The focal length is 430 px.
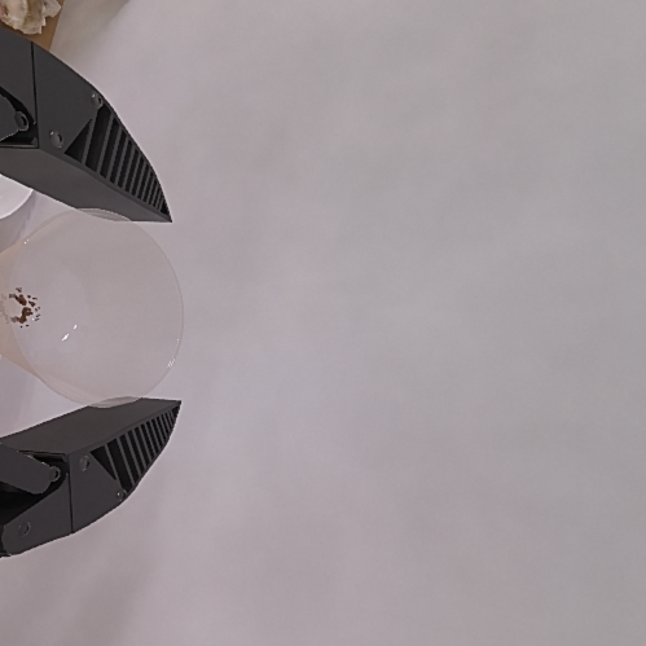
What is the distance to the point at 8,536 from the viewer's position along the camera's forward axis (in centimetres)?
9.0

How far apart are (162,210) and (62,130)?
0.05 meters

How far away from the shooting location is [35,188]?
0.462ft

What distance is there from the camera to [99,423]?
0.14 meters

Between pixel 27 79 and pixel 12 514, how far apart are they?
0.10m

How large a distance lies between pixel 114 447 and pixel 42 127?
84 mm

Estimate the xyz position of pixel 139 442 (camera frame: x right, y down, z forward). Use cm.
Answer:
(-6.5, 4.2, 14.2)

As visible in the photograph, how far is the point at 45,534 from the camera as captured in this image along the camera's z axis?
10.0 cm

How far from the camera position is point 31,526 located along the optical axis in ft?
0.32

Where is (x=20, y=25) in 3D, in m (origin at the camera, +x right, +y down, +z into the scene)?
(-0.291, -0.266, 0.471)

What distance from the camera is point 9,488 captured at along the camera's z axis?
0.10 metres

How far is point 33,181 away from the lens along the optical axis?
0.14m

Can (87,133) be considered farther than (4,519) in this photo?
Yes

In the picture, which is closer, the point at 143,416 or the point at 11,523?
the point at 11,523

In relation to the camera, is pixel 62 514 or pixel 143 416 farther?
pixel 143 416

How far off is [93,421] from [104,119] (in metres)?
0.09

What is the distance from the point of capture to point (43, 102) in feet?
0.37
